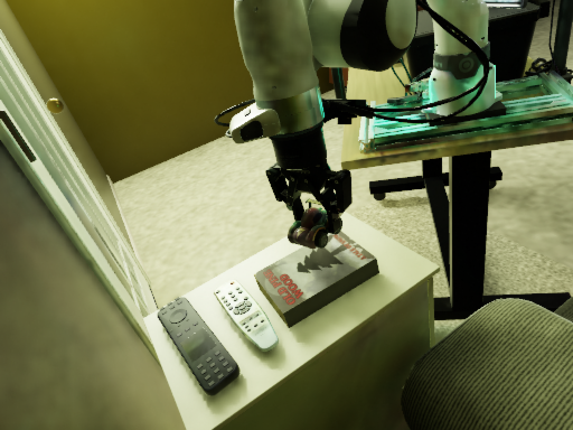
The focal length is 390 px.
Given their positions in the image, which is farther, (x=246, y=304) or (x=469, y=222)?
(x=469, y=222)

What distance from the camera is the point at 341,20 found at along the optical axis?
0.444 meters

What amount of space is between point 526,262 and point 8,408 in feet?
5.453

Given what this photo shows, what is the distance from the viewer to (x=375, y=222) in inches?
76.44

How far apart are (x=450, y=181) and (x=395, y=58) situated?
2.136 ft

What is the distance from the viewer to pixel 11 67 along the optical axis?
3.992ft

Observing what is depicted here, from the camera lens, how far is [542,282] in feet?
4.642

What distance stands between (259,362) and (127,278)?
3.124 ft

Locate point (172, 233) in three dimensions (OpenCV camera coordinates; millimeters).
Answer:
(-686, 111, 2333)

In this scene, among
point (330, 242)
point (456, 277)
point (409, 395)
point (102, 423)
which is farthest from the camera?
point (456, 277)

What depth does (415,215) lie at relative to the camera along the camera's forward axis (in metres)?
1.909

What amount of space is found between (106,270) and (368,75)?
3.872 feet

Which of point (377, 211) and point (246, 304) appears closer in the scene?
point (246, 304)

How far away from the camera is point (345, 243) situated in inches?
25.36

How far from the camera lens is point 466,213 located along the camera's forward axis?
3.429ft

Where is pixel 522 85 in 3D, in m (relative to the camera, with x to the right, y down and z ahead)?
(0.632, -0.347, 1.036)

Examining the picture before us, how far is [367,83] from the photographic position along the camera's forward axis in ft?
4.780
